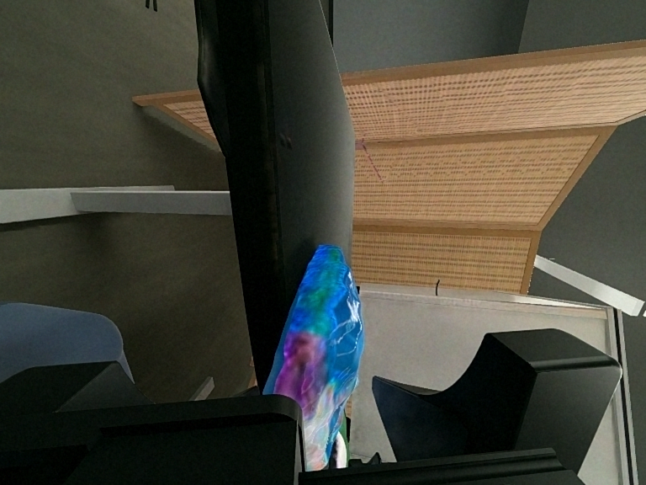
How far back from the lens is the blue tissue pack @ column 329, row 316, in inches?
4.4 in from the camera.
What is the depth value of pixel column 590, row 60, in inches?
The depth is 18.9 in.
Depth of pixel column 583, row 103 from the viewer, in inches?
I'd say 25.7 in.
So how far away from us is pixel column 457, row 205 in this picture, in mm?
1105 mm.
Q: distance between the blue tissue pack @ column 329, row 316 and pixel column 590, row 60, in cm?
My estimate is 85.1 cm.
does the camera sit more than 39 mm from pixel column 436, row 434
Yes
